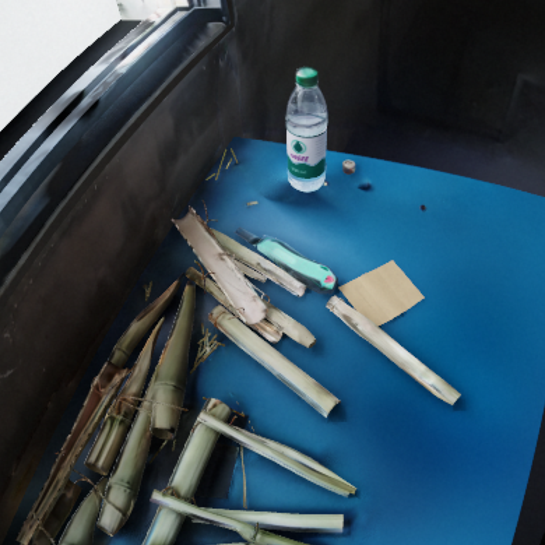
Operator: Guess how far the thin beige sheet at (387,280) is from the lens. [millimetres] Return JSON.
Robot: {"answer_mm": 789}
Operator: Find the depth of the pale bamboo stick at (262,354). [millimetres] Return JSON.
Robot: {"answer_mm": 703}
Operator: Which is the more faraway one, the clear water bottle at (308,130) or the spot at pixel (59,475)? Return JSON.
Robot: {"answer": "clear water bottle at (308,130)"}
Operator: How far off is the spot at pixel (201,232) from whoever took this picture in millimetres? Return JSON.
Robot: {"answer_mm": 846}
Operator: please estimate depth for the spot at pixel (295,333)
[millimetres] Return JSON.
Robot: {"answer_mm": 717}
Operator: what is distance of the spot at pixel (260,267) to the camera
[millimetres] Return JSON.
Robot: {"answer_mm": 796}
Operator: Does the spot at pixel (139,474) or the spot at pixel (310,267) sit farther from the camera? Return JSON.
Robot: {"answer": "spot at pixel (310,267)"}
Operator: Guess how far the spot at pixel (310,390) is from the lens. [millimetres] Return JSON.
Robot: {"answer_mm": 666}
